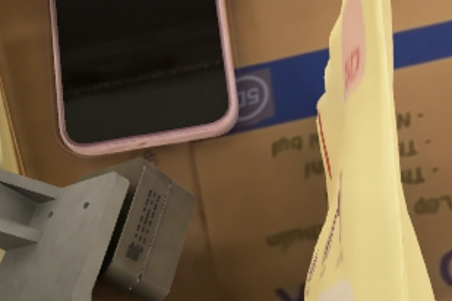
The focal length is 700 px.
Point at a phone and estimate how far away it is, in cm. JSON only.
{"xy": [107, 13], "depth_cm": 32.0}
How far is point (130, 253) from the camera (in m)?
0.205
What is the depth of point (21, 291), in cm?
20.9
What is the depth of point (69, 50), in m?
0.317
